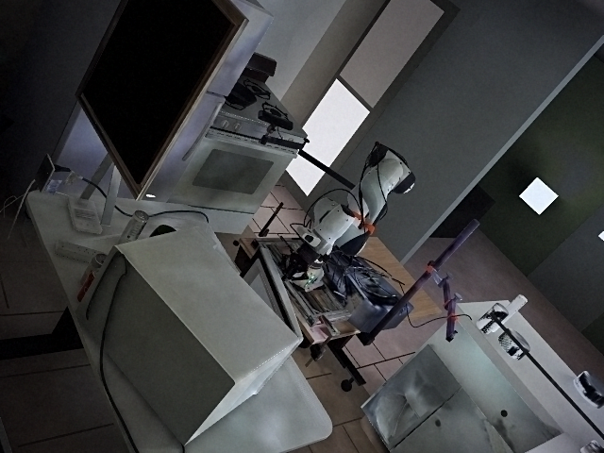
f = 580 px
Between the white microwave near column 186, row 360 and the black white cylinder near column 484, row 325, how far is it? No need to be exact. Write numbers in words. Six feet.
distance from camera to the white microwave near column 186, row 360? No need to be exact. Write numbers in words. Five feet.
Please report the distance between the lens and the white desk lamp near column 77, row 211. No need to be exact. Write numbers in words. Seven feet.
